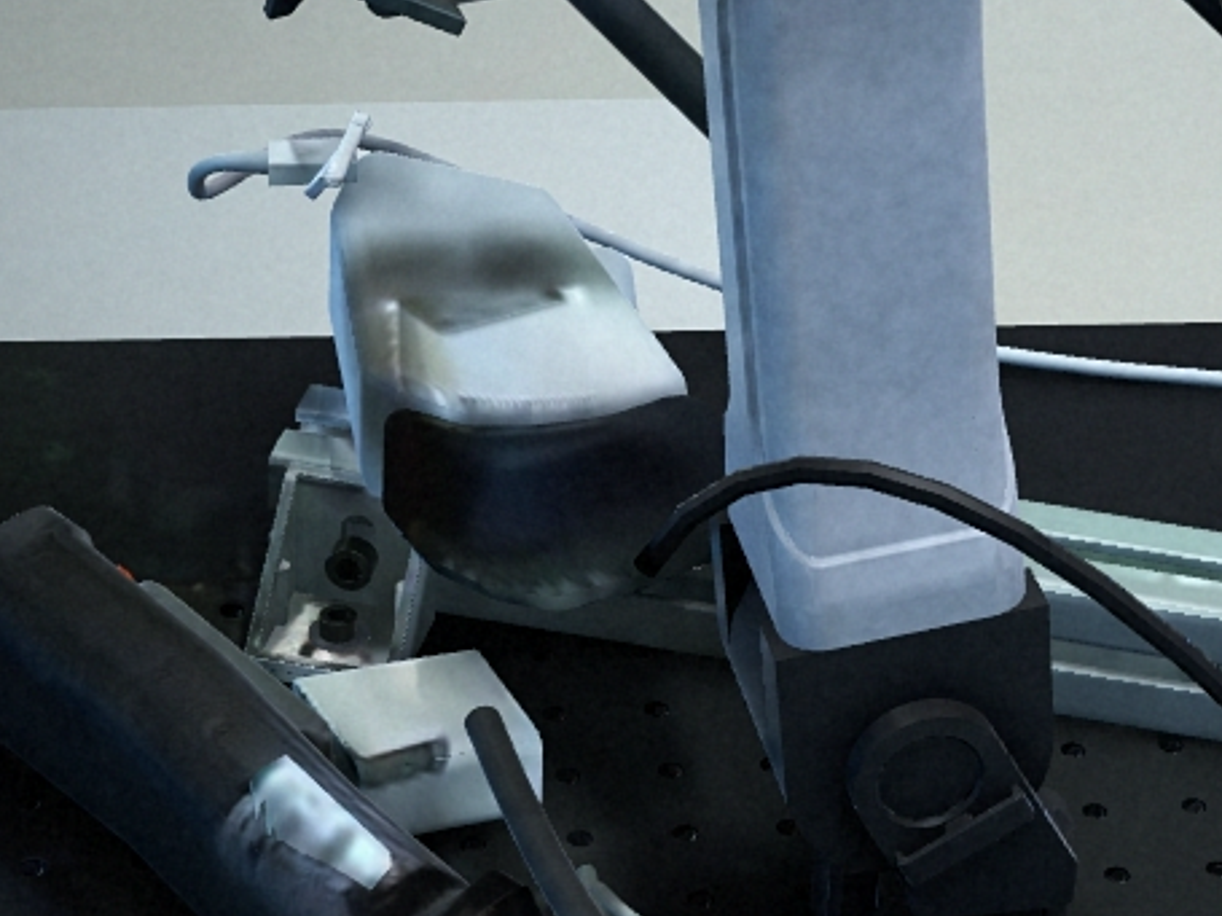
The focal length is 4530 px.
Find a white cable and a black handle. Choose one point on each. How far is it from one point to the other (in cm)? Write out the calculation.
White cable: pixel (1217, 380), depth: about 132.5 cm
Black handle: pixel (294, 828), depth: about 99.8 cm
Difference in the image plane: about 21.9 cm
Depth difference = 132.5 - 99.8 = 32.7 cm
Straight-line distance = sqrt(difference in the image plane^2 + depth difference^2) = sqrt(21.9^2 + 32.7^2) = 39.4 cm
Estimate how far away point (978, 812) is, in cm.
101.1
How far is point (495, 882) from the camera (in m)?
0.99
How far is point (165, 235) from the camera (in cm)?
273.2
